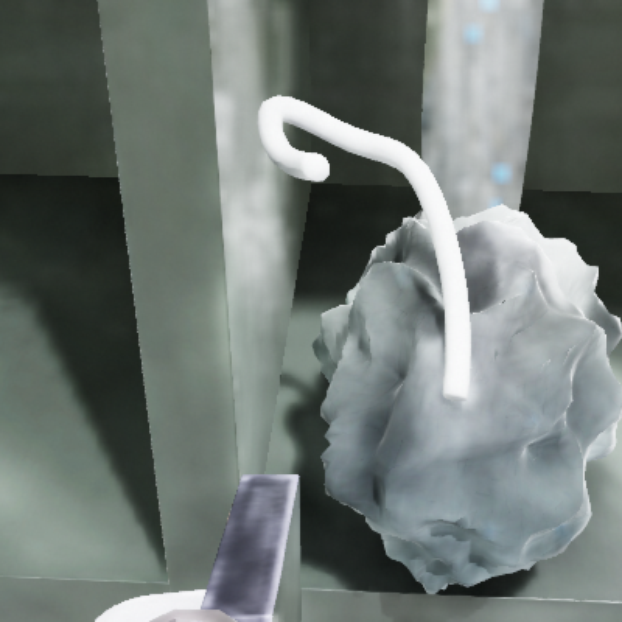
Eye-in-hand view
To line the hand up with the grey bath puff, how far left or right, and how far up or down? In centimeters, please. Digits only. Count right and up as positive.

-1.4, 0.3

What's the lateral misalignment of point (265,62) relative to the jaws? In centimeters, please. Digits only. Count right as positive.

-6.0

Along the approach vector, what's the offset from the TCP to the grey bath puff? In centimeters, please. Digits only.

8.0

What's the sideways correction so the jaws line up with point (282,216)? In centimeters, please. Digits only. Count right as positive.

-6.0

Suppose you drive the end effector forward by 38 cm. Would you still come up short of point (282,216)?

no

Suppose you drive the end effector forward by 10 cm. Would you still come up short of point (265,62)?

yes

